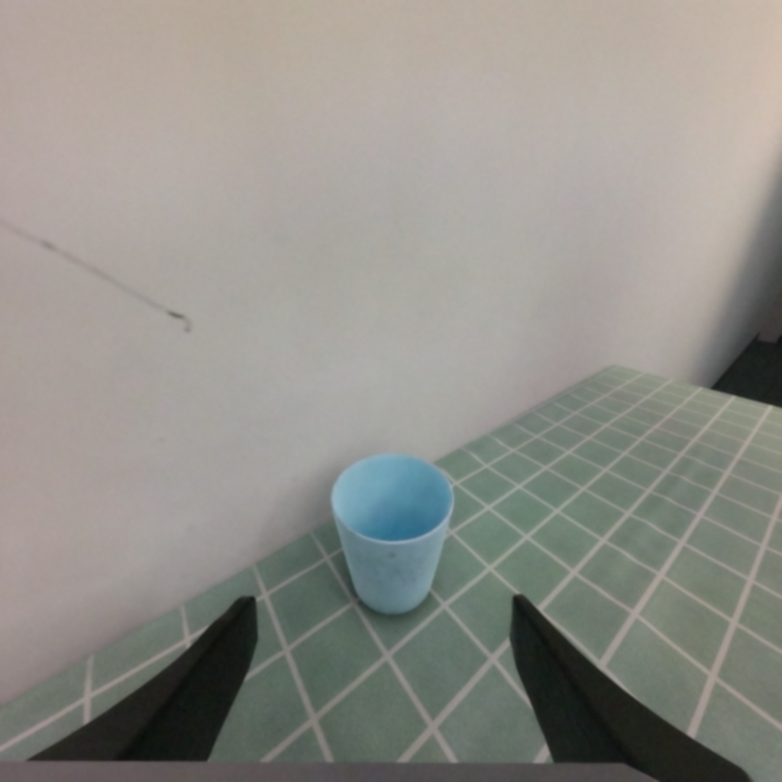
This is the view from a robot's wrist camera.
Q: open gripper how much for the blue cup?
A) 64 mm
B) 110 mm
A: A
